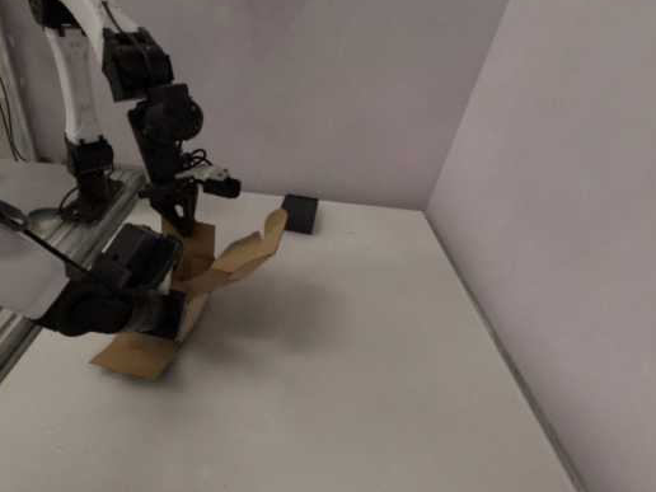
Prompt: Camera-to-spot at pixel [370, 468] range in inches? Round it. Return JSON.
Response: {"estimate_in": 17}

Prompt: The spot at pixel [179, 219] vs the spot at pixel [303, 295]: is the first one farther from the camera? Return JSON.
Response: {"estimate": false}

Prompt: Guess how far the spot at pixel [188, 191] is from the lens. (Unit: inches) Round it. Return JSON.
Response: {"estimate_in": 21}

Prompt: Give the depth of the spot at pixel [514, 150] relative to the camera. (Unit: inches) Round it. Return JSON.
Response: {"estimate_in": 30}

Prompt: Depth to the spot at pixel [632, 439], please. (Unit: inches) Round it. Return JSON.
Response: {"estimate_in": 19}

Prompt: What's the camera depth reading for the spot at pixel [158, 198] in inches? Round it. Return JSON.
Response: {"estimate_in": 20}

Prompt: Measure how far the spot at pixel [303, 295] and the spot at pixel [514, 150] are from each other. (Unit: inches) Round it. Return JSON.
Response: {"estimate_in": 17}

